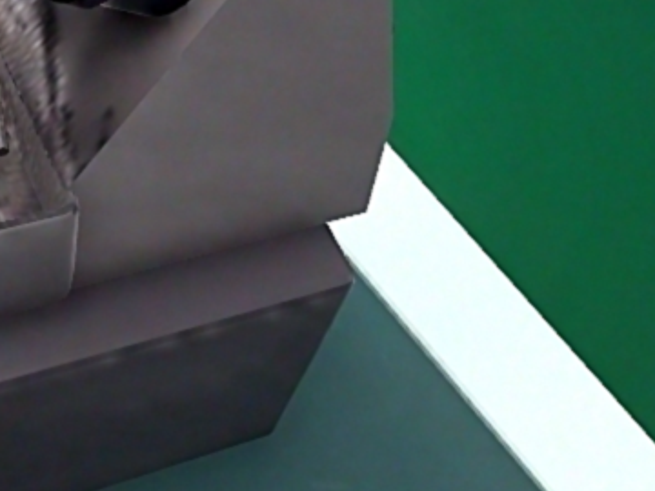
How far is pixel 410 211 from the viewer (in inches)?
15.94

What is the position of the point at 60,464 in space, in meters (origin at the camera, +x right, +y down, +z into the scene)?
(-0.060, 0.049, 0.304)

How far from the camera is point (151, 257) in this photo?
279 millimetres

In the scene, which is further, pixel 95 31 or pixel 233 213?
pixel 233 213

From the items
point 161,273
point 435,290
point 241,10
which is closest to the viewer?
point 241,10

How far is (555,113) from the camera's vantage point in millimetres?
454

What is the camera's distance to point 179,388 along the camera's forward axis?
0.978ft

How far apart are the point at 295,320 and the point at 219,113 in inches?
2.18

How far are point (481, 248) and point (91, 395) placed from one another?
0.543 ft

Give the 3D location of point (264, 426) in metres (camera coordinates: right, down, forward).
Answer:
(-0.016, 0.045, 0.343)

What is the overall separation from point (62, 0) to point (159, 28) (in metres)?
0.022

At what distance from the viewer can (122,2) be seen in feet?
0.793

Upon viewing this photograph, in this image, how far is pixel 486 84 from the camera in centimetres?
45.3

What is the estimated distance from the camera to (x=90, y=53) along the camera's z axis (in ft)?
0.845

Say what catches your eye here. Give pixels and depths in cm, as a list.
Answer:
- soldering iron stand (250, 11): 25.0 cm
- soldering station (46, 413): 27.8 cm

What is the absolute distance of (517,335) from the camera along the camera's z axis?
390 mm

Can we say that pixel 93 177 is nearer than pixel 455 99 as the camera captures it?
Yes

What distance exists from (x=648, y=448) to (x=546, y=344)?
0.128 feet
